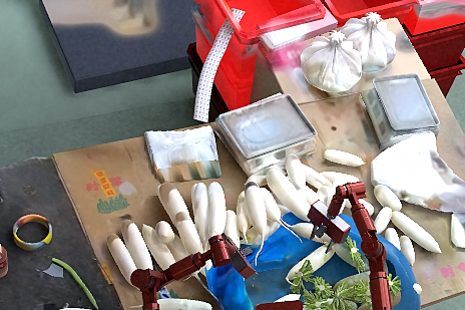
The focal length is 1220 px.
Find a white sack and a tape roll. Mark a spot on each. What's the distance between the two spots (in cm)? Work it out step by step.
White sack: at (411, 172), depth ≈ 486.9 cm
Tape roll: at (43, 222), depth ≈ 465.8 cm
Gap across the image ≈ 145.7 cm
Depth gap = 486.9 − 465.8 = 21.1 cm
Total distance = √(gap across the image² + depth gap²) = √(145.7² + 21.1²) = 147.2 cm
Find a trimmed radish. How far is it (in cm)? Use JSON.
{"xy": [163, 257], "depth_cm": 454.7}
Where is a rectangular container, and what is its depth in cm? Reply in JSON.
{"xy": [256, 135], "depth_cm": 490.4}
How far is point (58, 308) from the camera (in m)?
4.453
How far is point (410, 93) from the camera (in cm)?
511.3
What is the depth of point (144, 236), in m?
4.620
